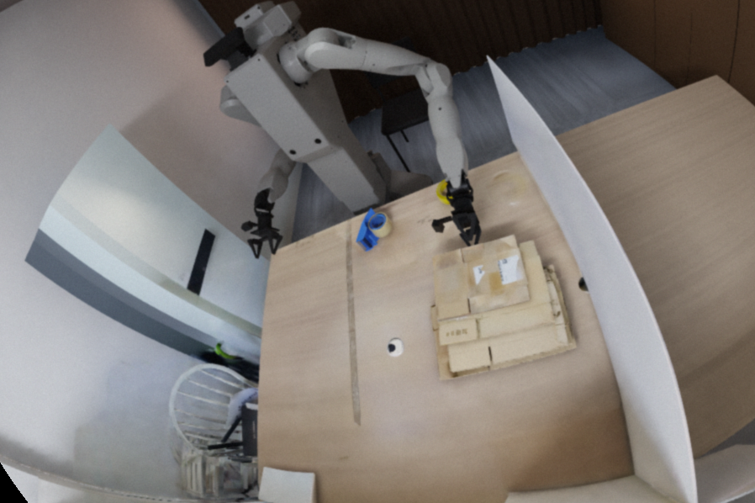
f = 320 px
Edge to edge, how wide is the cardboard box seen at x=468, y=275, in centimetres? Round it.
around 26cm

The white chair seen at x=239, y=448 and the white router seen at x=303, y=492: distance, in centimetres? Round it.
around 62cm

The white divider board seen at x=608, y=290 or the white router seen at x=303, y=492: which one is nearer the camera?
the white divider board

